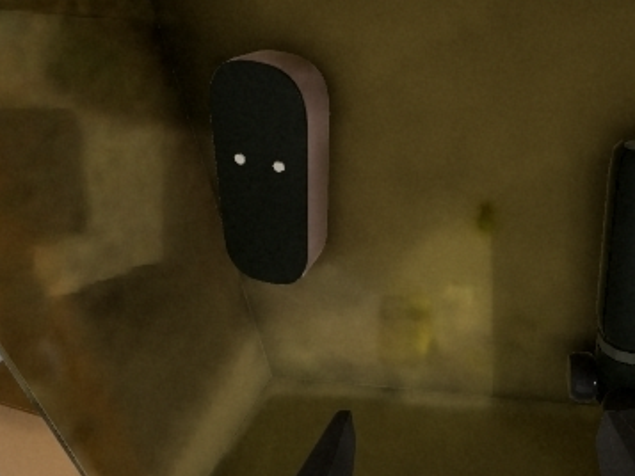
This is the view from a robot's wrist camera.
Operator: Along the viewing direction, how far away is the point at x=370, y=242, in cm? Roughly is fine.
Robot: 24 cm.
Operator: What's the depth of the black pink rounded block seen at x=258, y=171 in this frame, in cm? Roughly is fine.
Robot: 21 cm.
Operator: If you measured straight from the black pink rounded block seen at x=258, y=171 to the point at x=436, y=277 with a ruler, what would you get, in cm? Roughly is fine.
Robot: 10 cm.
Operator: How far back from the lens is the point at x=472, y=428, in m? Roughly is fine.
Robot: 0.25 m.
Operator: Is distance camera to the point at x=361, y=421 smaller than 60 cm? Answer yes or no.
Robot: Yes.
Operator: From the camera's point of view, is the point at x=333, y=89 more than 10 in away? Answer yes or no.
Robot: No.
